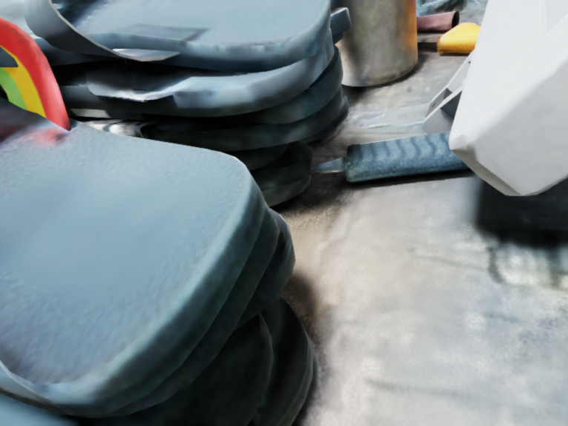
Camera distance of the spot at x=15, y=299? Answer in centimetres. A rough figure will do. The camera is 10 centimetres from the spot at x=15, y=299.
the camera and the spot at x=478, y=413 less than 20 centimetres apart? Yes
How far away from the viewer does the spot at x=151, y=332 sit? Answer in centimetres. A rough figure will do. About 7 centimetres from the camera.
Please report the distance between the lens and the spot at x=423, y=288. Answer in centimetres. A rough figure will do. The spot at x=423, y=288 sits about 15 centimetres away.
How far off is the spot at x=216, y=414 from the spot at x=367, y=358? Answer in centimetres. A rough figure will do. Just about 6 centimetres.
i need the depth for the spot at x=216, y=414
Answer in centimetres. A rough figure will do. 10 centimetres.
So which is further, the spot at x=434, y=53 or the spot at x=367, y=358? The more distant is the spot at x=434, y=53.
